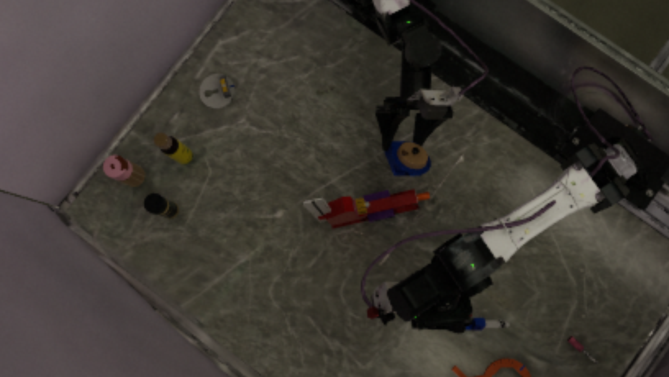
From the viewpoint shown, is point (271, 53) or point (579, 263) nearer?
point (579, 263)

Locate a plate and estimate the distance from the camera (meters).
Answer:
(212, 102), 1.557 meters

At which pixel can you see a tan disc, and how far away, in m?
(415, 159), 1.333 m

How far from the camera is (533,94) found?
4.897 ft

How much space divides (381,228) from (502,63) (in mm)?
434

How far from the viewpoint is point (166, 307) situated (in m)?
1.511

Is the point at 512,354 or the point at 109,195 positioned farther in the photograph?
the point at 109,195

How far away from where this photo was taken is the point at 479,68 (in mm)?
1518

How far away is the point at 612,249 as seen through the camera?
1.429m

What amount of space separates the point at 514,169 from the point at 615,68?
303mm

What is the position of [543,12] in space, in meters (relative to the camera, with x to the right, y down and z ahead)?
(0.444, -0.375, 1.520)

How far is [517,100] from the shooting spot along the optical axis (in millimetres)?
1497

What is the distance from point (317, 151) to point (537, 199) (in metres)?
0.606

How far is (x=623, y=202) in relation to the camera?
144.2cm

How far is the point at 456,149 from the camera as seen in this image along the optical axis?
149.4 cm

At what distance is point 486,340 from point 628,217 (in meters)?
0.382

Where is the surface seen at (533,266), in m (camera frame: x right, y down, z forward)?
(0.402, 0.157, 1.439)

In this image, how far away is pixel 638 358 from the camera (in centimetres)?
140.2
